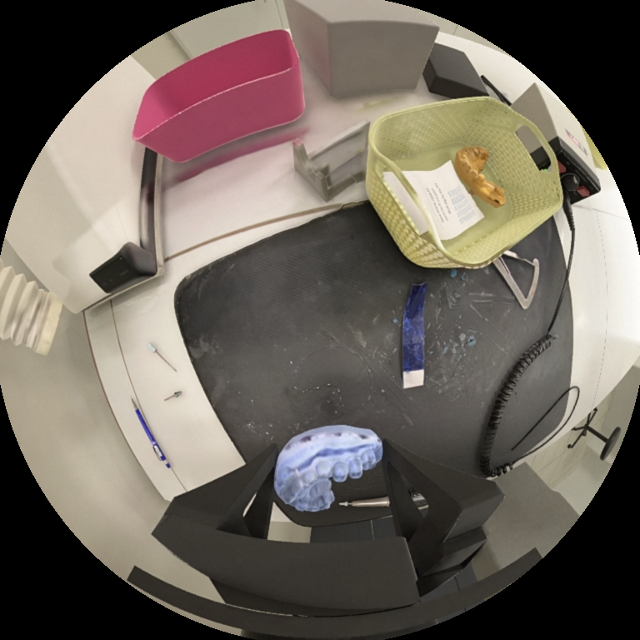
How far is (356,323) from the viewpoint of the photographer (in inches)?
7.88

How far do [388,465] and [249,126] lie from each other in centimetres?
30.4

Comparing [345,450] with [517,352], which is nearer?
[345,450]

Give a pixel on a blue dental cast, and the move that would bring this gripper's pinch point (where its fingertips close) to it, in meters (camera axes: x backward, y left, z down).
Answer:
(309, 464), offset (0.021, 0.011, -0.005)

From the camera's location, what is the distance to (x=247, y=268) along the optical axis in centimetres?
20.0

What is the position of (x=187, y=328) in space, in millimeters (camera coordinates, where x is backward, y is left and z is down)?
(-213, 143, 9)

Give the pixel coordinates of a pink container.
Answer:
(205,117)

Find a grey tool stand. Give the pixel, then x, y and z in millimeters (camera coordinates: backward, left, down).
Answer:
(313,166), at (-156, 5, -128)

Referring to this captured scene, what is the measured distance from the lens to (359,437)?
0.103 m

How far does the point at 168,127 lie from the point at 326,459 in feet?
0.933

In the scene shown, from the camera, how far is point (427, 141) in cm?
14.7

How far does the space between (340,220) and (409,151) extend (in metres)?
0.100

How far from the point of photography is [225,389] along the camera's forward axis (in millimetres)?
220

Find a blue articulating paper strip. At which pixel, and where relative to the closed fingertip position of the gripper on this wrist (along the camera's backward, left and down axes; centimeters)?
(413, 318), offset (-7.7, -8.0, -7.7)

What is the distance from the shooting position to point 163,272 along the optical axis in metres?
0.207

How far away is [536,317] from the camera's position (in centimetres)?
18.4

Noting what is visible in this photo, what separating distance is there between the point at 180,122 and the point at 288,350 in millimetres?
246

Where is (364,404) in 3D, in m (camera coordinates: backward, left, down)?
(-0.211, -0.045, 0.084)

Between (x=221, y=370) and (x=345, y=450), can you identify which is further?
(x=221, y=370)

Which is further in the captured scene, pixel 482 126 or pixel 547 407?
pixel 547 407

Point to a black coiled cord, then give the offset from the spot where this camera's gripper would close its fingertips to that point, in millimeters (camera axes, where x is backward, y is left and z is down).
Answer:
[492,427], offset (-77, -201, 53)

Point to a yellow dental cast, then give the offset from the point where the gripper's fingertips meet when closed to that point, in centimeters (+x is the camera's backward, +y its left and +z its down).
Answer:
(467, 160), offset (-2.2, -12.9, -22.2)

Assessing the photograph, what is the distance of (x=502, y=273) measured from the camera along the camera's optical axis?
178mm
